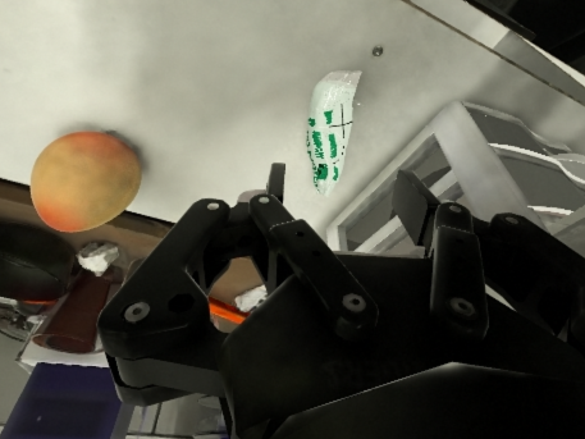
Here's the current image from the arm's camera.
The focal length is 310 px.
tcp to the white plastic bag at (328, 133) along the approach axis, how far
7.6 centimeters.

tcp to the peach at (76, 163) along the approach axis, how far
5.8 centimeters.

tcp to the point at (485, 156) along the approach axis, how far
3.0 centimeters.

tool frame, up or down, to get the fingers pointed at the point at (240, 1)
Up.

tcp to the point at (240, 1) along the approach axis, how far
7.0 centimeters.

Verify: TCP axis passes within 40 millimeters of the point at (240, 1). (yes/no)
No.

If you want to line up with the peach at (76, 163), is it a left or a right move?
Left.

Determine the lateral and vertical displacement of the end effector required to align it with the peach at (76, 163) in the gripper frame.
18.2 centimeters left, 1.5 centimeters down.

